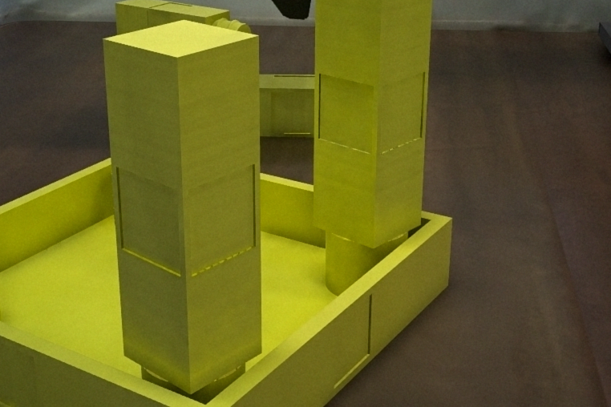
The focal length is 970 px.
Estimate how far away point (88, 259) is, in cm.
41.6
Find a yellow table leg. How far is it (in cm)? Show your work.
Position in the image: (384, 205)
Edges: (314, 103), (426, 108)
Size in the image = √((426 - 314)² + (108 - 103)²) = 112 px
Actual size ≈ 4.2 cm
Distance from the camera = focal length × actual size / size in the image = 970 × 4.2 / 112 = 36.4 cm
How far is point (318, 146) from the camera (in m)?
0.37
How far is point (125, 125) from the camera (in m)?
0.27
